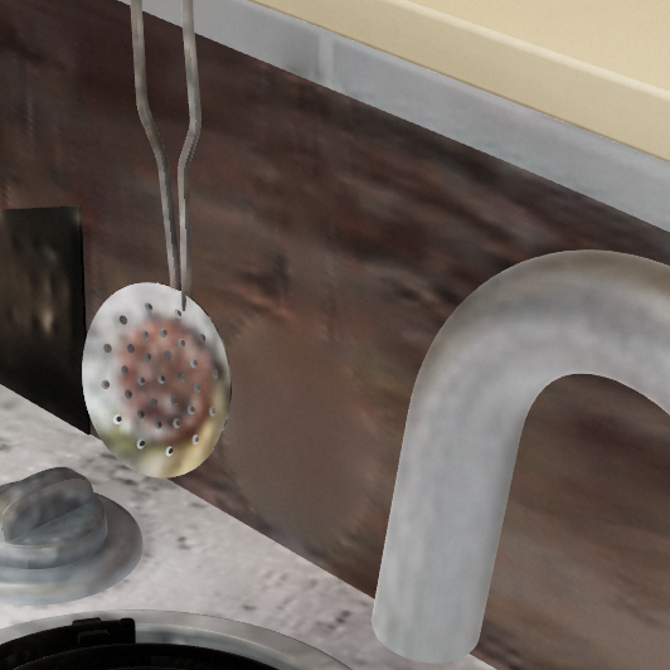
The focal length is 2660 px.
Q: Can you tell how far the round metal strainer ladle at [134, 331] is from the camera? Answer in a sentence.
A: From the look of it, the round metal strainer ladle at [134, 331] is 24.5 inches from the camera.
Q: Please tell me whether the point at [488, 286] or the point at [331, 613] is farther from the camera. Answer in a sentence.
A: Between the point at [331, 613] and the point at [488, 286], the one that lies farther from the camera is the point at [331, 613].
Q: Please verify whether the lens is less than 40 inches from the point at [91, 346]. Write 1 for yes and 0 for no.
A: 1
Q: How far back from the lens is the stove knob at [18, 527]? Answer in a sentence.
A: The stove knob at [18, 527] appears at a camera distance of 26.7 inches.
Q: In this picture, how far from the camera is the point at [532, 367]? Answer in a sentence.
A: The camera depth at the point at [532, 367] is 15.9 inches.
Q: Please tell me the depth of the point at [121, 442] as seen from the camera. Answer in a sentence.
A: In camera coordinates, the point at [121, 442] has a depth of 24.7 inches.
